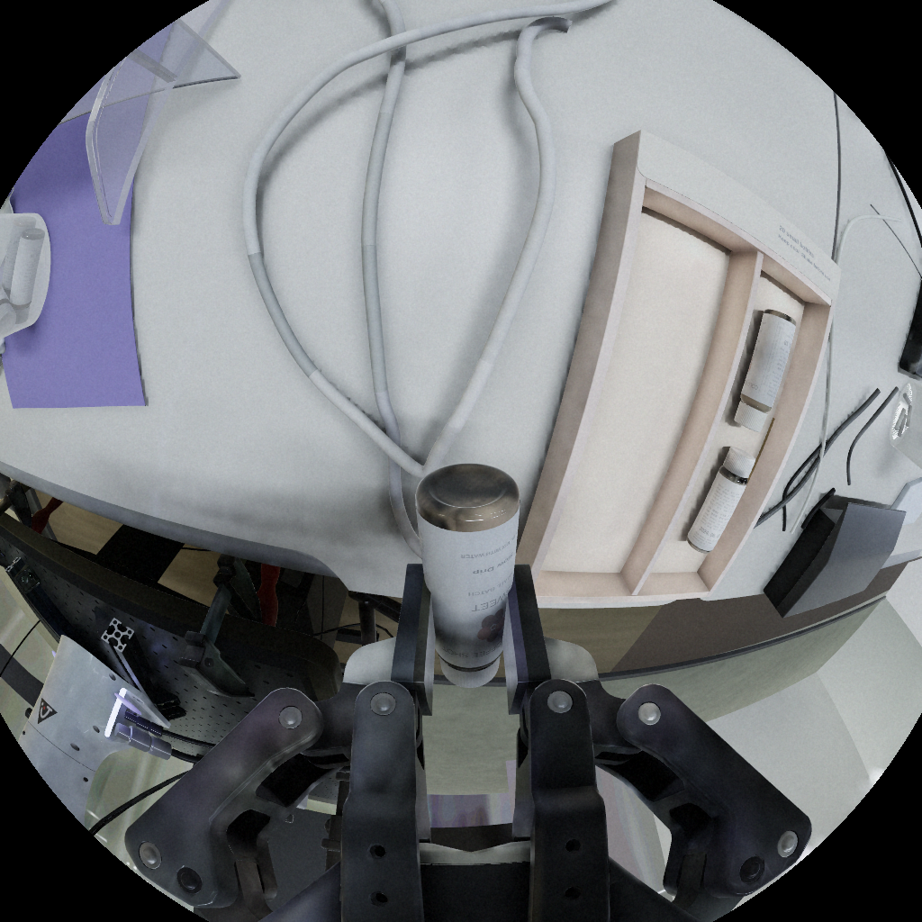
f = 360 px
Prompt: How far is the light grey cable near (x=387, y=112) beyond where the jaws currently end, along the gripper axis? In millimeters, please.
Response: Around 106 millimeters to go.

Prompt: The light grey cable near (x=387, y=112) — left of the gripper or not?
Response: Yep

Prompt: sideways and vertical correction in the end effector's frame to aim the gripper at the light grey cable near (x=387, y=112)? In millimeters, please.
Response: It's 37 millimeters to the left and 173 millimeters up.

